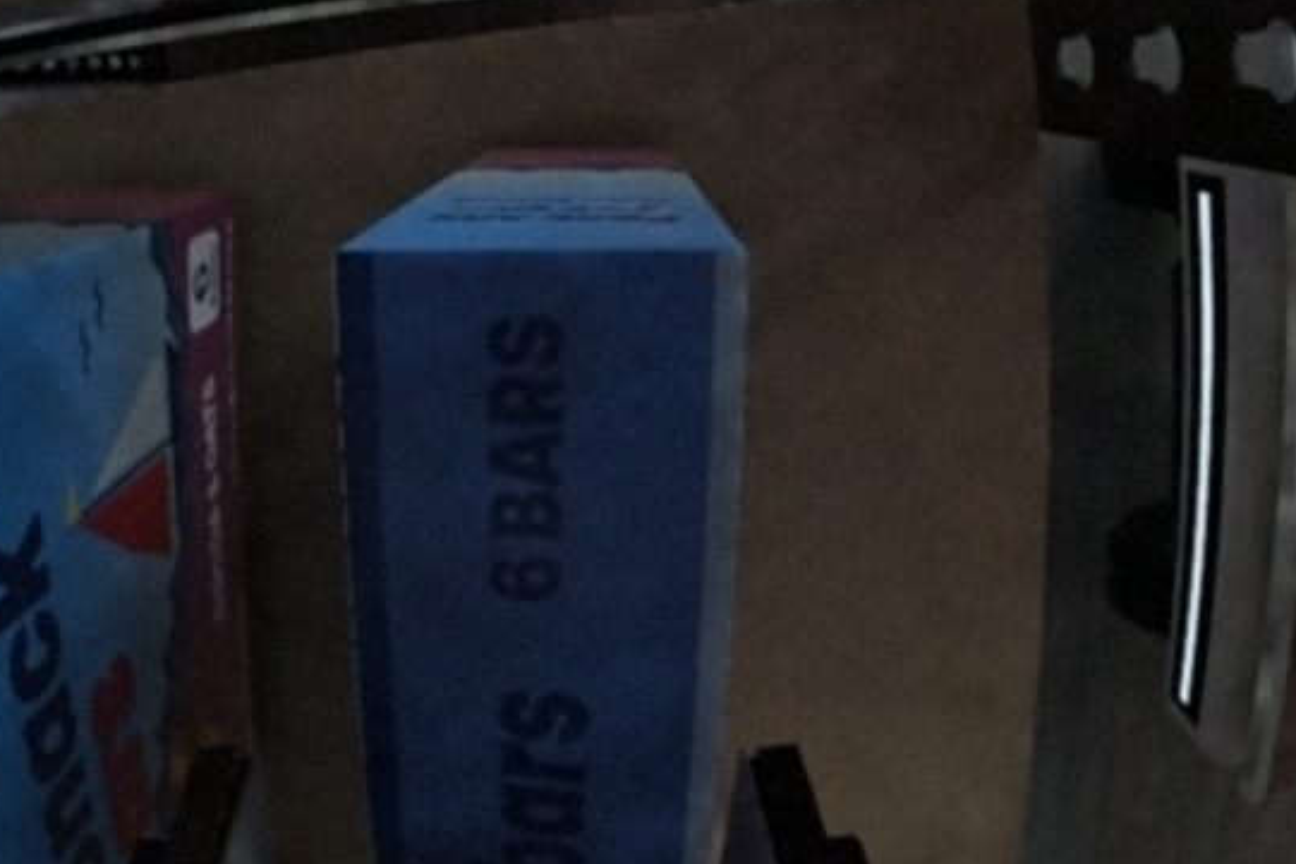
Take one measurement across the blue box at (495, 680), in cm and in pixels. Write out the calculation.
Physical size ≈ 3.7 cm
Edge pixels: (356, 680), (725, 680)
Size in the image = 725 - 356 = 369 px
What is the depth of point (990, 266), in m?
0.23
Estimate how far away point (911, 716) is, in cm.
25.2
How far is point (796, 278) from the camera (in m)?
0.23
